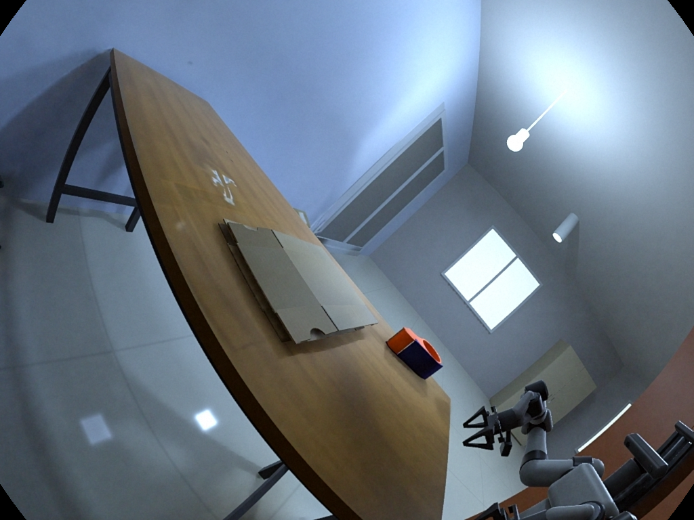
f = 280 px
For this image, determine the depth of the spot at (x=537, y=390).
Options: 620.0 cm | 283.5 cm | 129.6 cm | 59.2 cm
59.2 cm
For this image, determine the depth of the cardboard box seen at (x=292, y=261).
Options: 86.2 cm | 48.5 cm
48.5 cm
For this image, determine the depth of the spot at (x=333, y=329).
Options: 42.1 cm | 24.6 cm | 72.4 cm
42.1 cm
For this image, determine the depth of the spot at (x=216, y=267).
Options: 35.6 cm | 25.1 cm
35.6 cm
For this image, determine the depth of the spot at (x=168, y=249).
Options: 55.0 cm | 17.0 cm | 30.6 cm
30.6 cm
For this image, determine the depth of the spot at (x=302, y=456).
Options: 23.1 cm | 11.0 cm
23.1 cm
